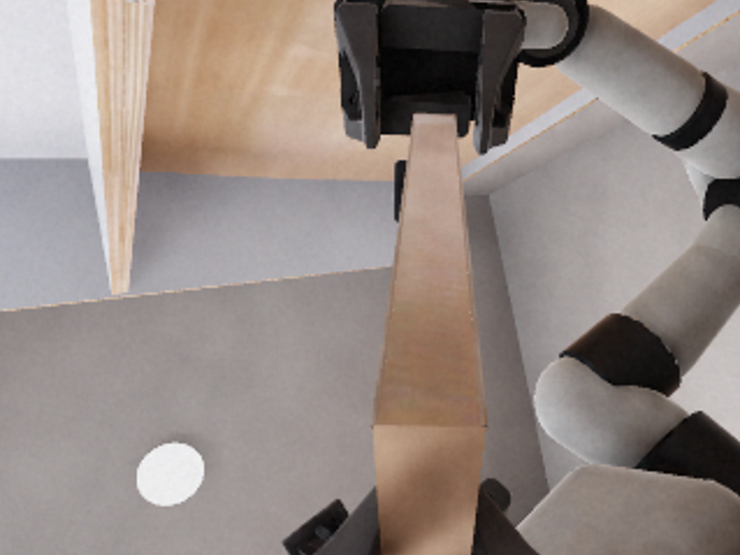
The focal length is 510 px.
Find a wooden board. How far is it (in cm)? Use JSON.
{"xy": [439, 505], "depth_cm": 7.7}
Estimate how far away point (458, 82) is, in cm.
30.2
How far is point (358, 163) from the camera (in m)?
1.733
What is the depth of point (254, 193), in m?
1.688
